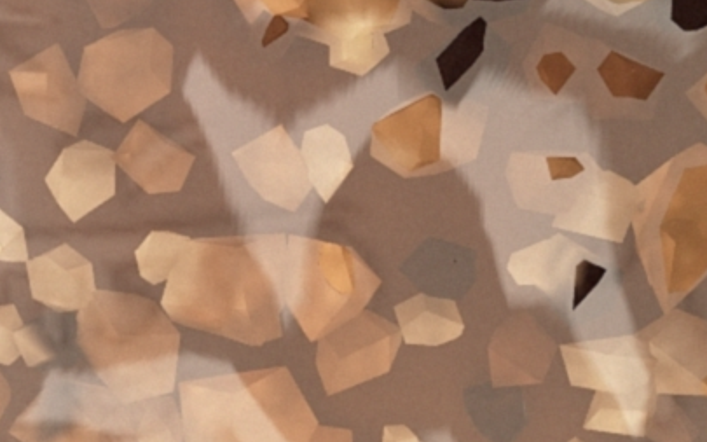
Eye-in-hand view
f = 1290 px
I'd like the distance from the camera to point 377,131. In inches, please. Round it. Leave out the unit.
3
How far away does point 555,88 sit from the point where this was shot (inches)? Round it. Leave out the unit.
3
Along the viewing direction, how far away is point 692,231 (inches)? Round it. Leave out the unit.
3
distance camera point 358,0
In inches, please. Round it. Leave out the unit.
3
